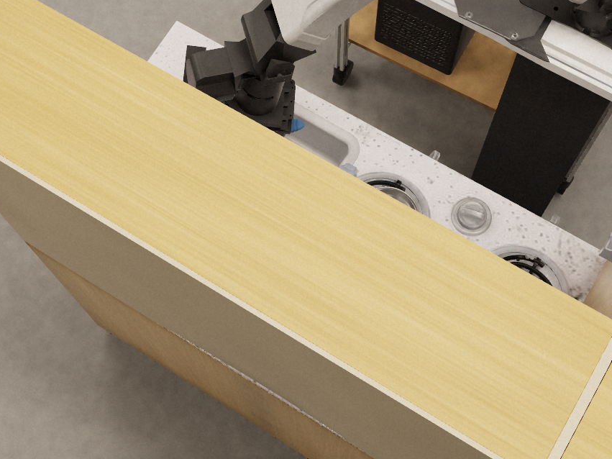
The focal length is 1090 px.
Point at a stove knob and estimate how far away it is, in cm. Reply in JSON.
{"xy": [476, 214], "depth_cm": 144.0}
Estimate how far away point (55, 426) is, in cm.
201.4
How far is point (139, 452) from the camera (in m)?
1.99
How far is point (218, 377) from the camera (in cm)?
158.6
